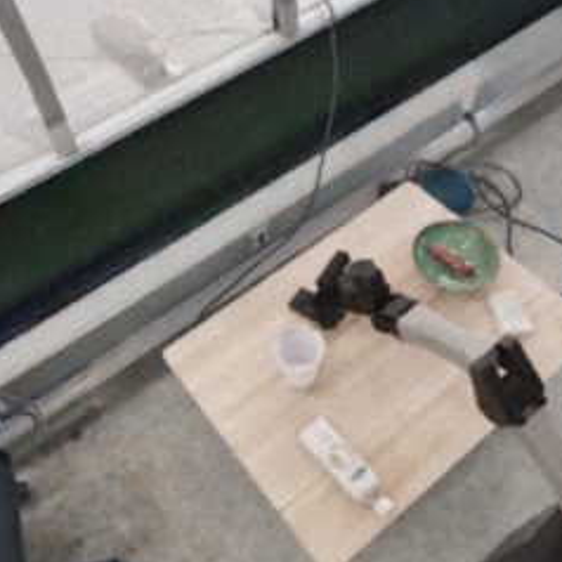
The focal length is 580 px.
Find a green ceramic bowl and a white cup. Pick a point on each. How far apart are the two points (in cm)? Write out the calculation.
Green ceramic bowl: pixel (466, 246), depth ≈ 140.3 cm
White cup: pixel (298, 341), depth ≈ 123.9 cm
Difference across the image ≈ 47.1 cm
Depth difference = 140.3 - 123.9 = 16.4 cm
Total distance = √(difference across the image² + depth difference²) = √(47.1² + 16.4²) = 49.9 cm
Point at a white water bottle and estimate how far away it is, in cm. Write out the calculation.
Position in the image: (334, 452)
Edges: (308, 425), (377, 501)
Size in the image = √((377 - 308)² + (501 - 425)²) = 103 px
Actual size ≈ 19.1 cm
Depth = focal length × actual size / size in the image = 580 × 19.1 / 103 = 107.6 cm
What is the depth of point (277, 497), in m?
1.152
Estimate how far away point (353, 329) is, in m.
1.332
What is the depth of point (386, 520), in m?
1.111
